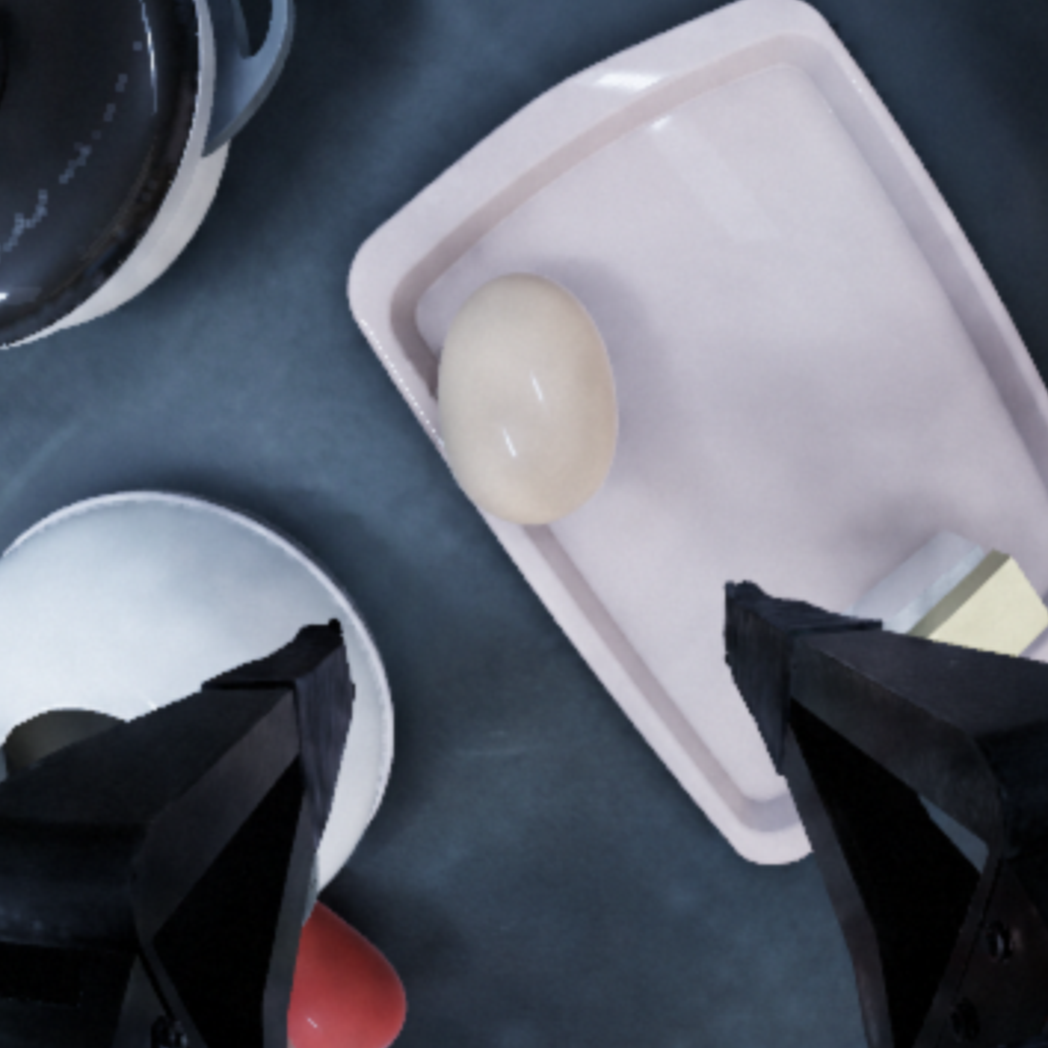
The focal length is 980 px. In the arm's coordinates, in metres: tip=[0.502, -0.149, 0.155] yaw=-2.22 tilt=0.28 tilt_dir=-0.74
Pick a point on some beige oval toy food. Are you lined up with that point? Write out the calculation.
Beige oval toy food: at (546, 439)
Where the gripper would land: (507, 521)
Gap right in the picture ≈ 0.008 m
Gap up in the picture ≈ 0.020 m
Picture right, in the arm's axes = (cos(yaw), sin(yaw)) = (cos(-2.22), sin(-2.22)) = (-0.605, -0.797)
Picture up, in the arm's axes = (-sin(yaw), cos(yaw)) = (0.797, -0.605)
Move = gap right · picture right + gap up · picture up = 0.008 · (-0.605, -0.797) + 0.020 · (0.797, -0.605) = (0.011, -0.018) m
New position = tip + move = (0.502, -0.149) + (0.011, -0.018) = (0.513, -0.167) m
Length of the move = √(0.011² + (-0.018)²) = 0.021 m
Lined up (within 0.02 m)? 0.021 ≥ 0.02, so no
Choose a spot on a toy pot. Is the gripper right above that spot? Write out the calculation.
Toy pot: at (250, 75)
Where the gripper would land: (507, 521)
Gap right in the picture ≈ -0.050 m
Gap up in the picture ≈ 0.103 m
Picture right, in the arm's axes = (cos(yaw), sin(yaw)) = (cos(-2.22), sin(-2.22)) = (-0.605, -0.797)
Picture up, in the arm's axes = (-sin(yaw), cos(yaw)) = (0.797, -0.605)
Move = gap right · picture right + gap up · picture up = -0.050 · (-0.605, -0.797) + 0.103 · (0.797, -0.605) = (0.112, -0.022) m
New position = tip + move = (0.502, -0.149) + (0.112, -0.022) = (0.614, -0.171) m
Length of the move = √(0.112² + (-0.022)²) = 0.114 m
Lined up (within 0.02 m)? 0.114 ≥ 0.02, so no
